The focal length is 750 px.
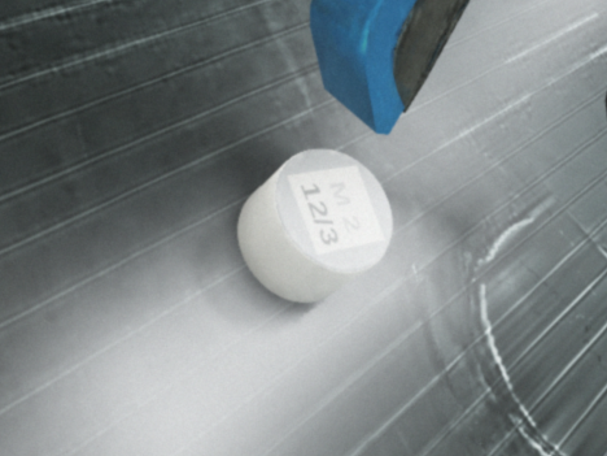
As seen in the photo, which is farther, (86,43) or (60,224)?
(86,43)

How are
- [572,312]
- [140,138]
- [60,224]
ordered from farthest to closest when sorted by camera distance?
[572,312], [140,138], [60,224]

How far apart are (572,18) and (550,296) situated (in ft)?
0.51

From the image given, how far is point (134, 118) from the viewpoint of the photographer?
231 millimetres

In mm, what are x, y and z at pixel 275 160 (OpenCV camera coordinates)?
(-9, -22, 250)

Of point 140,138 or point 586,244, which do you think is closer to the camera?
point 140,138

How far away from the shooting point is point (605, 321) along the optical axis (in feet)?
0.96

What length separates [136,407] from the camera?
199mm

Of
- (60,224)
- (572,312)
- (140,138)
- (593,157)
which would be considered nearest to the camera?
(60,224)

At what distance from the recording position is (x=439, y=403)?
242 mm

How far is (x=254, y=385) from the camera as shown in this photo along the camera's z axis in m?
0.22

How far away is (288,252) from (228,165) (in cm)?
4.4

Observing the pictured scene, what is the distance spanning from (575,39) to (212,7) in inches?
7.44

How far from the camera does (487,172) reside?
29.4cm

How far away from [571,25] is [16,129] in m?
0.27

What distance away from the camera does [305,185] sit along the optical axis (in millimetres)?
217

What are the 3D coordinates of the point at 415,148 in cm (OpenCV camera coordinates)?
(4.2, -3.0, 28.1)

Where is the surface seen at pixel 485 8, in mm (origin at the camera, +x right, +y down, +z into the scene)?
(82, -98, 334)

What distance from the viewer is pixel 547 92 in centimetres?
33.2

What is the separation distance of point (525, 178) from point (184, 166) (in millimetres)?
145

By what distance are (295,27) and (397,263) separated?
0.309 feet

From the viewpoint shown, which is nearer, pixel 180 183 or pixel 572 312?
pixel 180 183

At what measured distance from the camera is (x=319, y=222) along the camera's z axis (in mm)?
215
